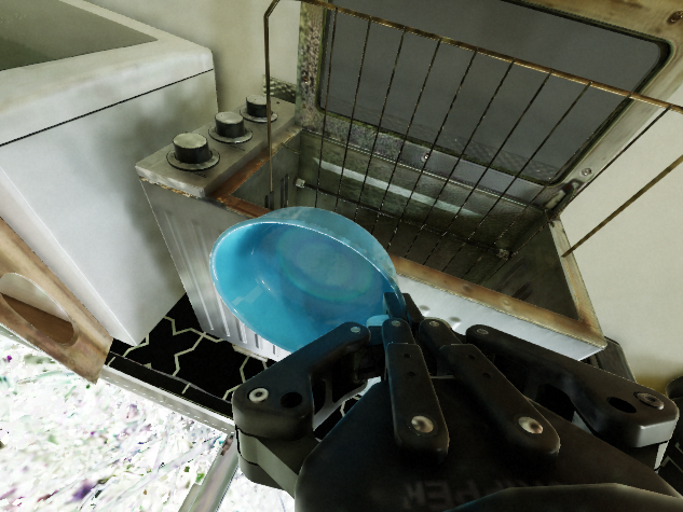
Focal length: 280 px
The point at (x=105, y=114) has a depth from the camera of 28.3 centimeters.
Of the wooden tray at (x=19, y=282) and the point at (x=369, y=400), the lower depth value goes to the point at (x=369, y=400).
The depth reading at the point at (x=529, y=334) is 23.0 centimeters.
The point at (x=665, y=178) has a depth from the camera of 34.0 centimeters.
